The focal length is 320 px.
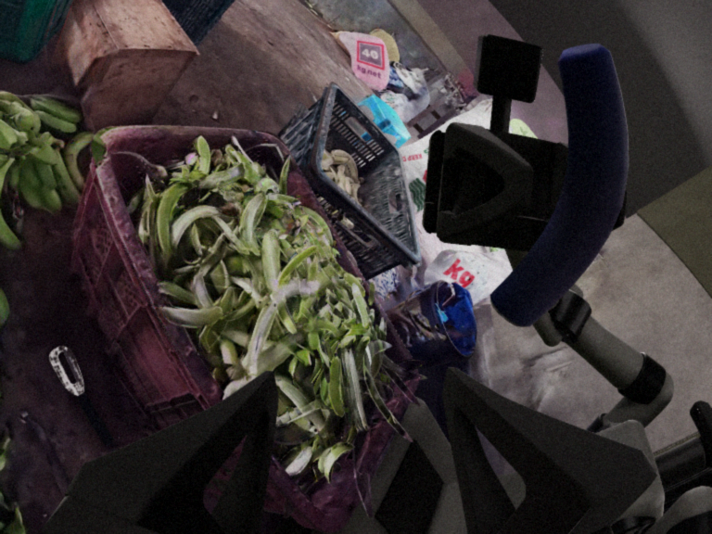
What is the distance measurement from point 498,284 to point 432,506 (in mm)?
890

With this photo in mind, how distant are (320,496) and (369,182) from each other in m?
0.960

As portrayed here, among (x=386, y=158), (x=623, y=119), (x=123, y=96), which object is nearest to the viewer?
(x=623, y=119)

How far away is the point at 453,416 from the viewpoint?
0.096 meters

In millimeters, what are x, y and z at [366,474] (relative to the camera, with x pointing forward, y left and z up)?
(340, -13, -255)

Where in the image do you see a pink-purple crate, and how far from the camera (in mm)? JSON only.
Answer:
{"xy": [174, 372], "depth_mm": 301}

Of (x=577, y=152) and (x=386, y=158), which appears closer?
(x=577, y=152)

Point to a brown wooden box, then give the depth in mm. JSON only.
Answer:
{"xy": [123, 82], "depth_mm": 450}

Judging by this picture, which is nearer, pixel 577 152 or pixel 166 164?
pixel 577 152

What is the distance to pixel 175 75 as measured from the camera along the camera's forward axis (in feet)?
1.843

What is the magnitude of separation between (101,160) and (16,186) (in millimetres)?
327

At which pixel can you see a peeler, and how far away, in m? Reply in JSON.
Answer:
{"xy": [80, 387], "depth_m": 0.330}

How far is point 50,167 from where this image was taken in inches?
13.66

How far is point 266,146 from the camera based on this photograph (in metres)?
0.496

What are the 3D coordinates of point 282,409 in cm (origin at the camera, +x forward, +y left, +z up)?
(31.8, 7.9, -15.3)

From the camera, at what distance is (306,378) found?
364 mm

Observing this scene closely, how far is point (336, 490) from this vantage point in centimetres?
32.3

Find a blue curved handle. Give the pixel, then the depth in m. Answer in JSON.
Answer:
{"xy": [590, 220], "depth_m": 0.096}

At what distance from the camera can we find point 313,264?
382 millimetres

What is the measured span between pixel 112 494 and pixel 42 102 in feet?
2.509

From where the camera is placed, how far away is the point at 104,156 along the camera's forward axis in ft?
0.817
